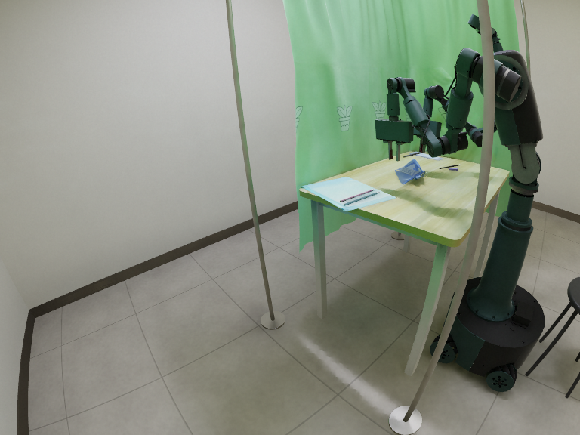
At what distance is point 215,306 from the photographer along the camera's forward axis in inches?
63.99

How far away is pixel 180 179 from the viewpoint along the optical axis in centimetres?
204.7

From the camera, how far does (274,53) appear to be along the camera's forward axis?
222.3 cm

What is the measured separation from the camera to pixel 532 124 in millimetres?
600

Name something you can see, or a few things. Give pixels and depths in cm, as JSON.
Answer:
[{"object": "blue mesh pen pouch", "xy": [404, 176], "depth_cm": 115.5}, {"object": "light blue folder", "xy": [323, 191], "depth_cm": 112.7}]

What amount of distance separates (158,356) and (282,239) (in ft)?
4.518

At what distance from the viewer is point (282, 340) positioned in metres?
1.340

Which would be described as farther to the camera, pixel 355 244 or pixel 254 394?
pixel 355 244

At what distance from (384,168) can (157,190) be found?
1.602 metres

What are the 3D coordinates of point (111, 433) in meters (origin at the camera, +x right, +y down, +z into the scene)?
(-0.795, 0.959, 0.794)

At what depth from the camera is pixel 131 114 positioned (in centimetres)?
166.0

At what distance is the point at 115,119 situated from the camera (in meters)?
1.597

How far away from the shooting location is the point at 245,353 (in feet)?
4.195

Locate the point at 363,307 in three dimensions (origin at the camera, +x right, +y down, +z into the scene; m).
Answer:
(0.420, 0.515, 1.500)

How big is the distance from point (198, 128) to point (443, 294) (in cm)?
209.2

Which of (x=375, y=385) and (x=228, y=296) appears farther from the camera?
(x=228, y=296)

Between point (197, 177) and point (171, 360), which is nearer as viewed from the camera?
point (171, 360)

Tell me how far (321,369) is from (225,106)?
6.497 feet
